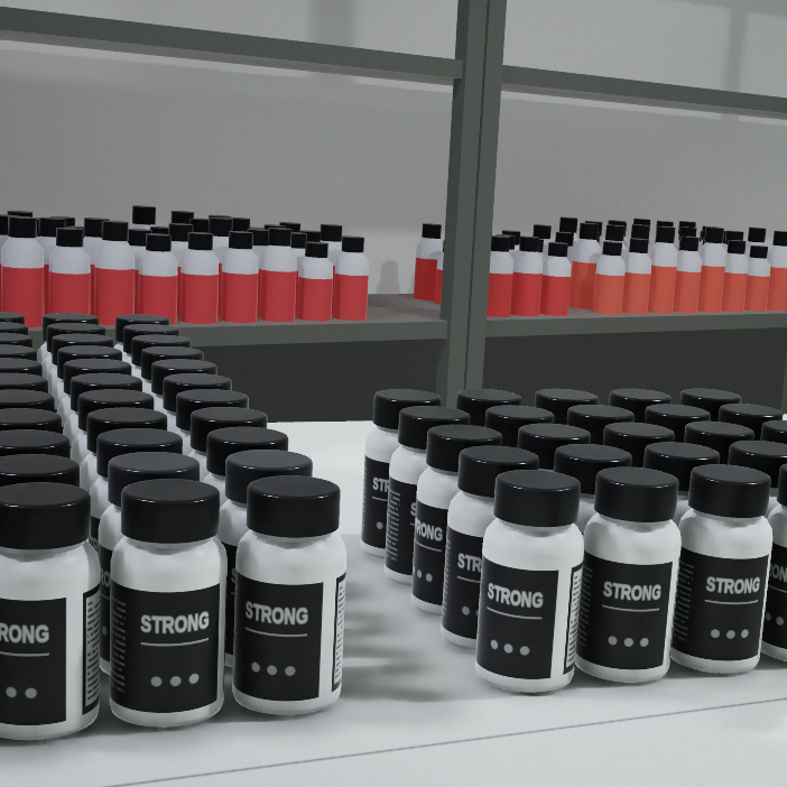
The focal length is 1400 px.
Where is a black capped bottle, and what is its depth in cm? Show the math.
Pixel: (635, 579)
Opposite edges: (622, 681), (637, 467)
Size in pixels = √((637 - 622)² + (681 - 467)²) = 215 px
Actual size ≈ 10.6 cm
Depth = focal length · actual size / size in pixels = 1400 · 10.6 / 215 = 69.0 cm
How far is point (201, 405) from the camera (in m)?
0.791
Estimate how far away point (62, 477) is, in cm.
61.7
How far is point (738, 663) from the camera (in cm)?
71.2
